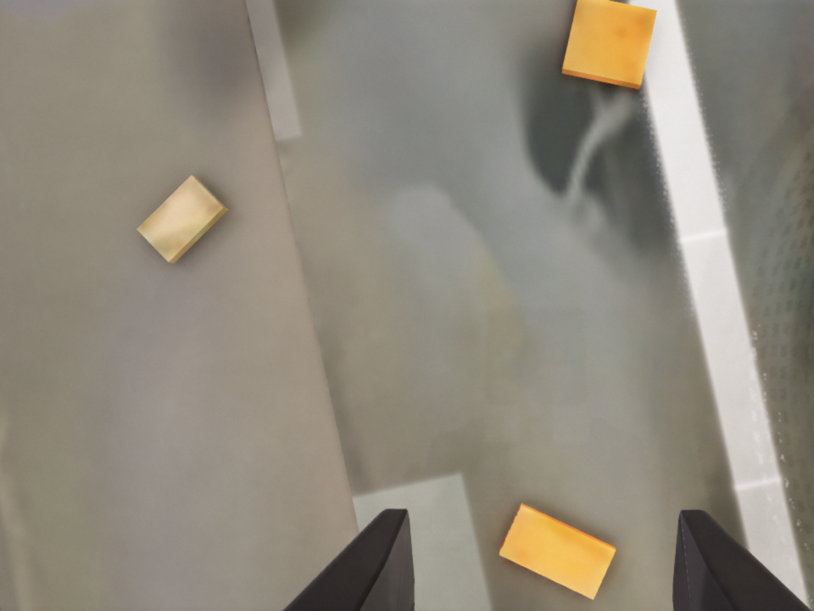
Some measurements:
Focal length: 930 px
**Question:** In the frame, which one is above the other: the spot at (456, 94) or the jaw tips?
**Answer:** The spot at (456, 94)

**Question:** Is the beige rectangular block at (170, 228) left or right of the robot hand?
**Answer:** Left

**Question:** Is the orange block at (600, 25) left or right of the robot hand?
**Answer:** Right

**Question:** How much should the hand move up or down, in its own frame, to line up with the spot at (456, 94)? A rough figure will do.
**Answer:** Up 1 in

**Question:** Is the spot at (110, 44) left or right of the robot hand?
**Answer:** Left

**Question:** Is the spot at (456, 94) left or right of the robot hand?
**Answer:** Left

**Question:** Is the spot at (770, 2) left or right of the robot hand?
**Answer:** Right

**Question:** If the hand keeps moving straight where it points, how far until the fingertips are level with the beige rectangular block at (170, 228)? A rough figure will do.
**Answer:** 4 in

